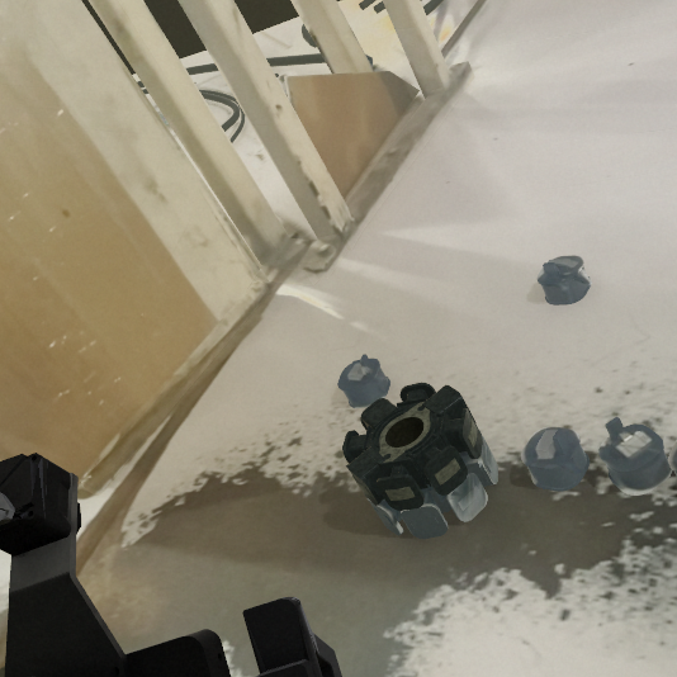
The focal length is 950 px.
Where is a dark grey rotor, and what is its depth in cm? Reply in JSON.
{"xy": [378, 462], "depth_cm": 53.8}
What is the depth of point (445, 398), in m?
0.55
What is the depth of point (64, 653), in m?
0.31
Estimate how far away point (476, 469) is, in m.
0.55
